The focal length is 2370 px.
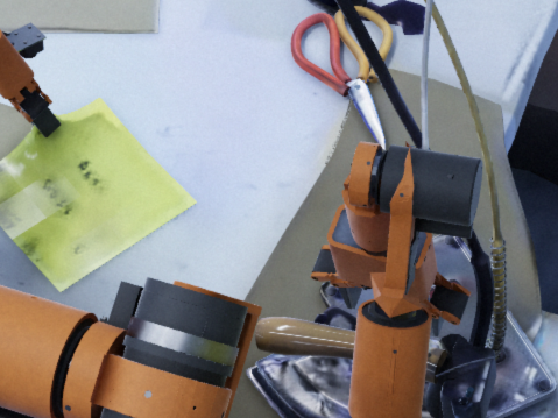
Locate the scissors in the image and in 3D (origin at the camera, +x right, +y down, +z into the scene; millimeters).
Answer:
(368, 106), at (94, -108, 2495)

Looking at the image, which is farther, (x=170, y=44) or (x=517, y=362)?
(x=170, y=44)

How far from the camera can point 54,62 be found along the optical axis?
8.412 ft

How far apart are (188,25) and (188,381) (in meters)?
1.035

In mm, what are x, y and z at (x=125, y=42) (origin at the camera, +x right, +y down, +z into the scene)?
(-167, -181, 2576)

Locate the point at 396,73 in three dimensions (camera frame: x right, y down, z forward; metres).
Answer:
(0.126, -0.144, 2.531)

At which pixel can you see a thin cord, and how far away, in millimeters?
[423,63], 1866 millimeters

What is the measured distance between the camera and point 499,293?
215.5 centimetres

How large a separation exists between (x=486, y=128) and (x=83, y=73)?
0.438 m

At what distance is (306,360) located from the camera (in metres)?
2.262

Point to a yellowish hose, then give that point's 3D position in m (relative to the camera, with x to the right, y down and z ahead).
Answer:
(498, 345), at (0.204, 0.127, 2.210)

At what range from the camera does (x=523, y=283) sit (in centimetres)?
236.2

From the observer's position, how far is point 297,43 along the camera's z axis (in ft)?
8.365

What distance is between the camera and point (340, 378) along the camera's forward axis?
225.0cm

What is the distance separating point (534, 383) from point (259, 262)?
0.309 m

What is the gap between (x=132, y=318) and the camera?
5.361 feet

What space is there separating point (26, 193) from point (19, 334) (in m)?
0.831

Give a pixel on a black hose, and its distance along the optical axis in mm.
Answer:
(344, 1), 1893 mm

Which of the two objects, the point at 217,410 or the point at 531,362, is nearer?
the point at 217,410

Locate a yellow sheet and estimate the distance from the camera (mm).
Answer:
(104, 206), 2442 mm

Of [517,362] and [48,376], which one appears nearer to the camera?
[48,376]

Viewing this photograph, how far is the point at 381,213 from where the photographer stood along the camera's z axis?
187.9 centimetres
